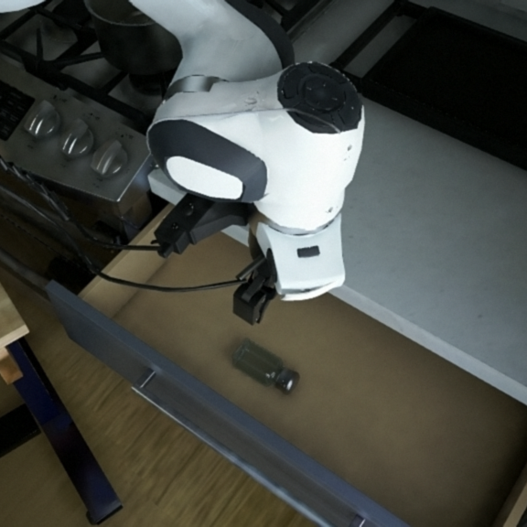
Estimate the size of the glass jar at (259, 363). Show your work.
True size ≈ 7.2 cm
Edges: (236, 349), (279, 376)
Apparent size = √((279 - 236)² + (376 - 349)²) = 51 px
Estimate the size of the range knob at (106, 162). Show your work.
True size ≈ 5.1 cm
Edges: (97, 172), (122, 148)
Apparent size = √((122 - 97)² + (172 - 148)²) = 35 px
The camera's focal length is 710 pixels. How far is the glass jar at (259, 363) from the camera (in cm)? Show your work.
Distance from the camera = focal length · true size / apparent size = 710 · 7.2 / 51 = 100.2 cm
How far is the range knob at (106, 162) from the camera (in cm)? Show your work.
Distance from the camera = focal length · true size / apparent size = 710 · 5.1 / 35 = 103.5 cm
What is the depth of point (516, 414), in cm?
98.4
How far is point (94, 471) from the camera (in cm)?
159.4
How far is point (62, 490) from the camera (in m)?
1.698
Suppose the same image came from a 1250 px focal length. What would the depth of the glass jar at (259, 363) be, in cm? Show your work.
Distance from the camera = focal length · true size / apparent size = 1250 · 7.2 / 51 = 176.5 cm
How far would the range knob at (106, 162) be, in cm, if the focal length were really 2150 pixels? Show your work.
Distance from the camera = focal length · true size / apparent size = 2150 · 5.1 / 35 = 313.3 cm
